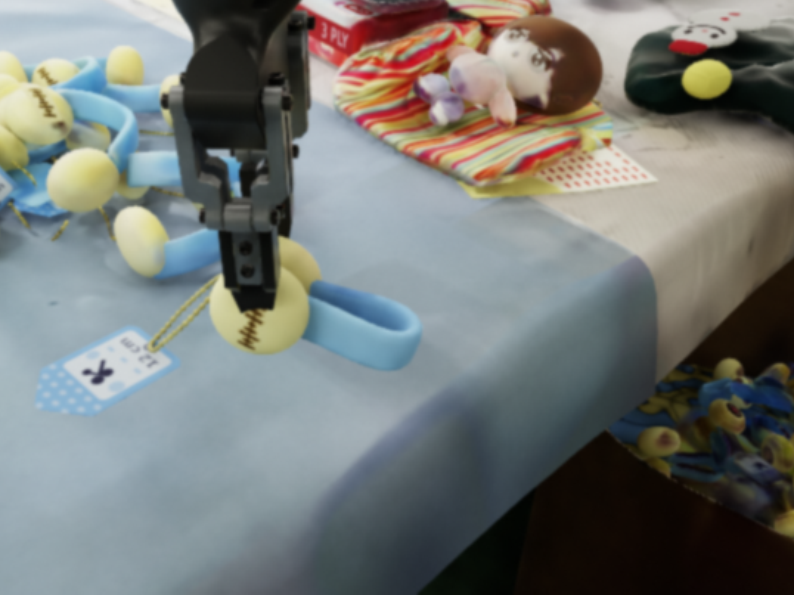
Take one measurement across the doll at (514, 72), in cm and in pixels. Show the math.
Physical size ≈ 15.6 cm
Opposite edges: (417, 96), (599, 52)
Apparent size = sqrt((599 - 417)^2 + (96 - 52)^2) = 187 px
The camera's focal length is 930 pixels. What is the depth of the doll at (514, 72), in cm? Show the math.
Distance = focal length * physical size / apparent size = 930 * 15.6 / 187 = 77.6 cm
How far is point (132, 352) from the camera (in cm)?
41.8
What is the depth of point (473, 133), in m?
0.752
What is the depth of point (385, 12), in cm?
81.1
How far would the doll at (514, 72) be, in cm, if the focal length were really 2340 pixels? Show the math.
Distance = focal length * physical size / apparent size = 2340 * 15.6 / 187 = 195.2 cm
